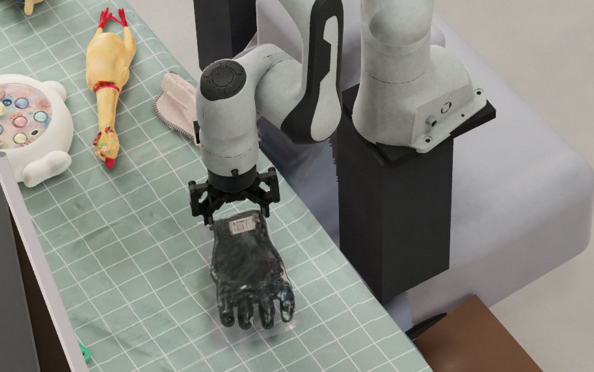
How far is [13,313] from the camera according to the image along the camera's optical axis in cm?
284.0

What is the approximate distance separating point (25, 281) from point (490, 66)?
6.480 ft

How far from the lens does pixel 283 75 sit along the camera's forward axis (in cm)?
356.5

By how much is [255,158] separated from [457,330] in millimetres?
844

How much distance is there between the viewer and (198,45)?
14.764 ft

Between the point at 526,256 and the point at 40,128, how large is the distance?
1000 mm

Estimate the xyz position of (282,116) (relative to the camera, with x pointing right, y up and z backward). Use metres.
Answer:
(-0.022, 0.101, -3.555)

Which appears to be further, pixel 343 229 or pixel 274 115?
pixel 343 229

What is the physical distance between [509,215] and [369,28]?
2.627 feet

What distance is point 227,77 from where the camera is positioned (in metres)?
3.53

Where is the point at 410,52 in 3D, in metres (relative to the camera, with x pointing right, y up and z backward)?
(0.177, 0.208, -3.775)

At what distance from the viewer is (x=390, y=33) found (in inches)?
142.81

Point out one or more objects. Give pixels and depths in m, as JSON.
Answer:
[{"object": "black glove", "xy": [231, 249], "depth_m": 3.730}, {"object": "yellow rubber chicken", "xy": [114, 64], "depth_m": 3.999}]

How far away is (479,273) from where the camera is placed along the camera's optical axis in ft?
14.32

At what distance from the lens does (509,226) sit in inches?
170.97

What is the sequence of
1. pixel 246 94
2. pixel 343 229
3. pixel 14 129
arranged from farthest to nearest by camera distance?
pixel 343 229 → pixel 14 129 → pixel 246 94

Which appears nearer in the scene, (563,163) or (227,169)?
(227,169)

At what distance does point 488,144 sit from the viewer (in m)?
4.44
